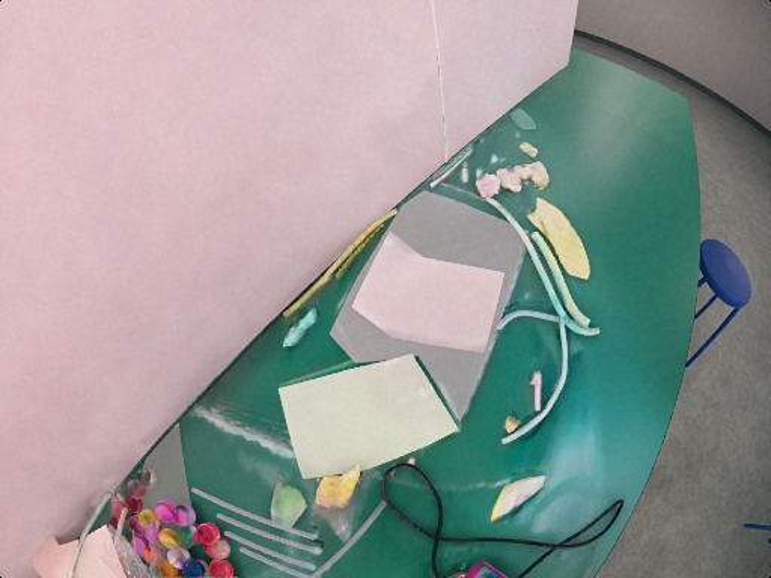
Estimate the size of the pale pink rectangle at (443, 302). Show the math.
True span ≈ 22.4 cm
Edges: (365, 265), (496, 327)
Span in the image = sqrt((496 - 365)^2 + (327 - 265)^2) = 145 px
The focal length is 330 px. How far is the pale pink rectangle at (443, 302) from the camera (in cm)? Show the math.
Distance = focal length * true span / span in the image = 330 * 22.4 / 145 = 51.0 cm
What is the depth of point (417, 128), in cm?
52.9
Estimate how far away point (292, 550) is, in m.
0.31
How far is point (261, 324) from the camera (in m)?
0.48
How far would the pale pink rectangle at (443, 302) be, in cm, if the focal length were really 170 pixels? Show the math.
Distance = focal length * true span / span in the image = 170 * 22.4 / 145 = 26.3 cm
